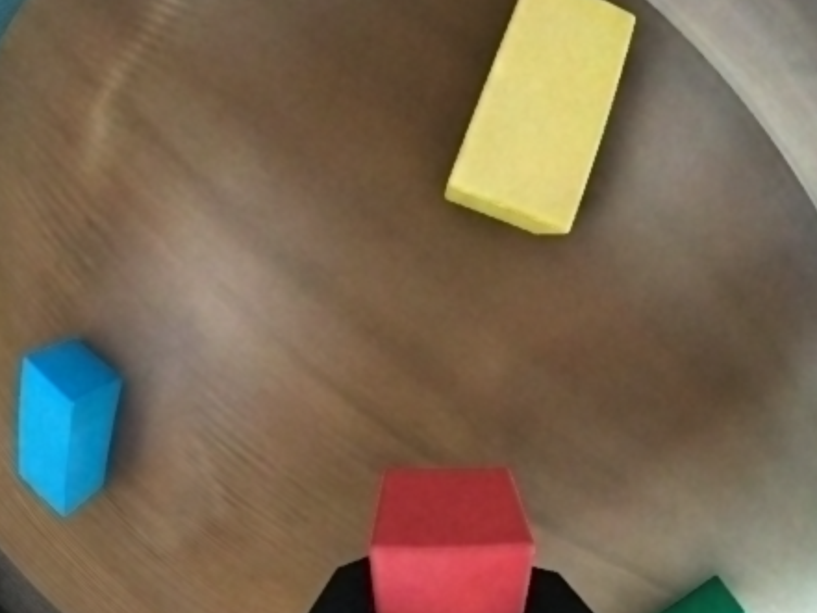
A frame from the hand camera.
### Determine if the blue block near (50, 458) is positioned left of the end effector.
yes

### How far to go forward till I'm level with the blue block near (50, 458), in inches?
0.7 inches

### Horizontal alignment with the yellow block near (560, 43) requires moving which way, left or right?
right

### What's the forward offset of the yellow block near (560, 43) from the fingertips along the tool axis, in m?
0.015 metres

